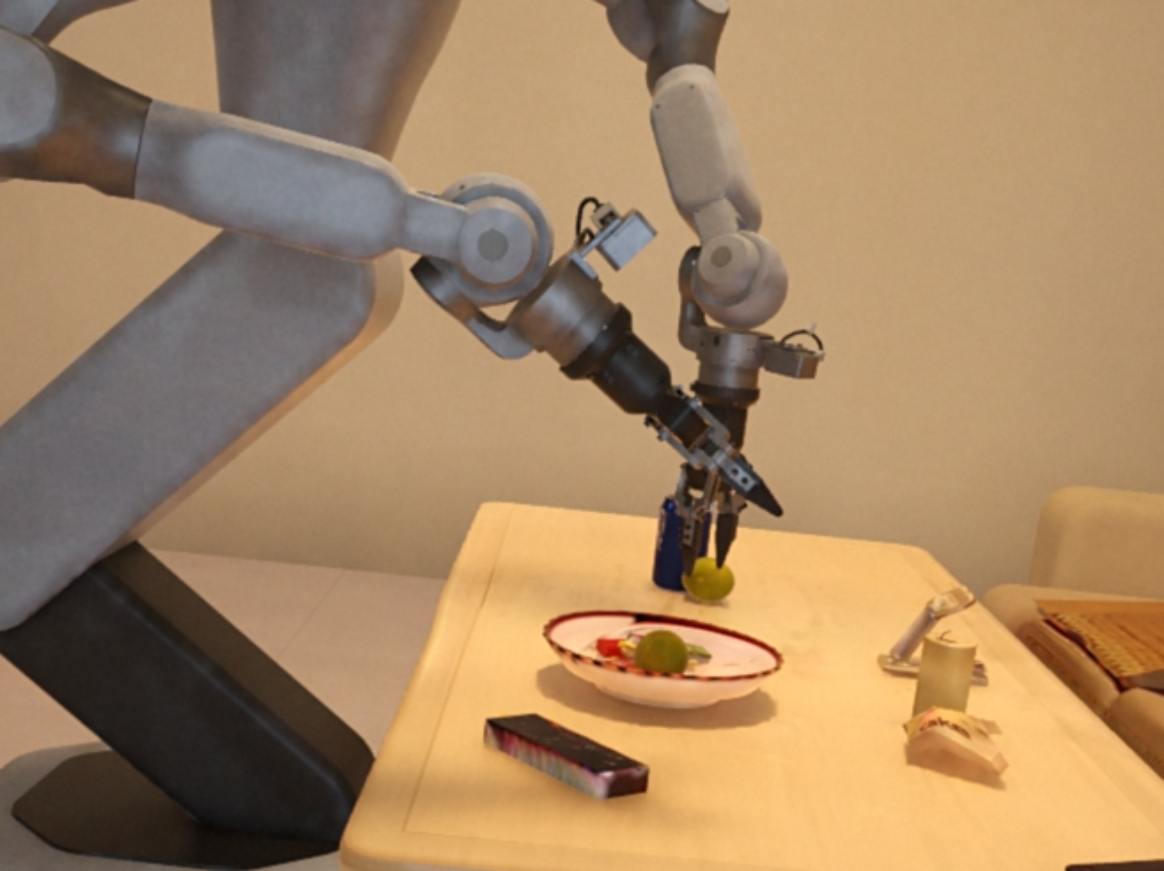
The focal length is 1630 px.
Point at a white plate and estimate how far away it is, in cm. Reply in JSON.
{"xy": [567, 634], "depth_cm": 159.5}
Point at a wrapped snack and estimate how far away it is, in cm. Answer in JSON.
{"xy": [950, 723], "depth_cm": 141.1}
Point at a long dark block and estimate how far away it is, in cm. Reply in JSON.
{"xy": [605, 769], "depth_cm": 124.9}
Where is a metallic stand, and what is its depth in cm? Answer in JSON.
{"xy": [902, 655], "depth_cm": 173.8}
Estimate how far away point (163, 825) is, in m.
1.505
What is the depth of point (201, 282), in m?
1.372
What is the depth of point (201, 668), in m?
1.480
